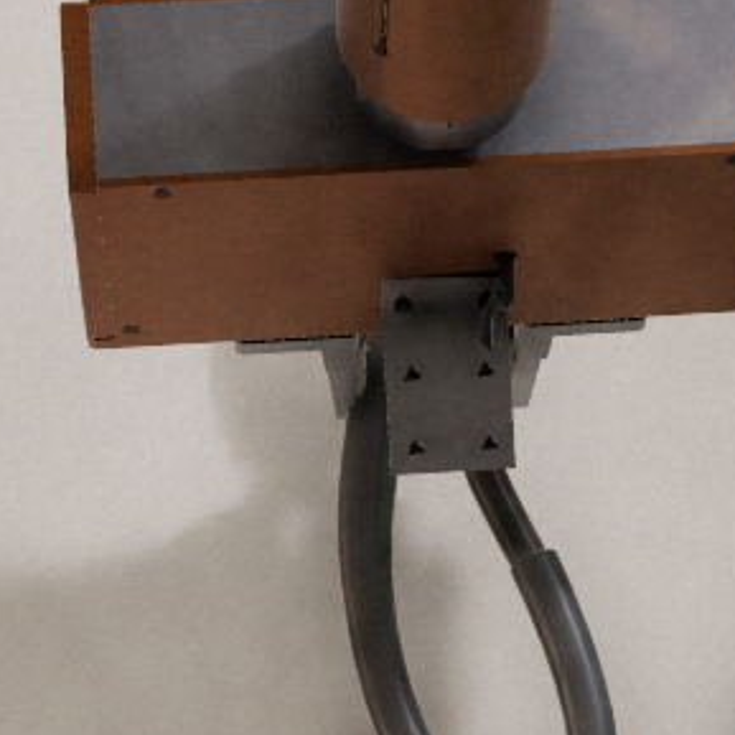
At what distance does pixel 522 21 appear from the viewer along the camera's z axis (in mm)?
963

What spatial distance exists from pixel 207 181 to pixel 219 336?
7.9cm

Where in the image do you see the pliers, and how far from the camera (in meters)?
[372,509], 1.151 meters

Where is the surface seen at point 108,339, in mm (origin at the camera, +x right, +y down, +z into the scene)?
(-56, -6, 1079)

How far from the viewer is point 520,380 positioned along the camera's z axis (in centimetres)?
115.1

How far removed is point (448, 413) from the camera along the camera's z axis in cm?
107.3

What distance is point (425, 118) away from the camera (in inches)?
38.99

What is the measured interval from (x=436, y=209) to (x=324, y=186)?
27 mm

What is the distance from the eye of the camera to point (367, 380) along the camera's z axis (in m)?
1.16

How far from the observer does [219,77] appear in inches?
40.10

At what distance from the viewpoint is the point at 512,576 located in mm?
1154

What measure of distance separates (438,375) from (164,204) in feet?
0.28

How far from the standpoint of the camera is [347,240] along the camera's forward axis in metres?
1.04

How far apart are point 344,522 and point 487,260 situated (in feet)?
0.39

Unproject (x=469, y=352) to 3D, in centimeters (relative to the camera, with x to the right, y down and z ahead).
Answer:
(2.2, -0.3, 107.3)
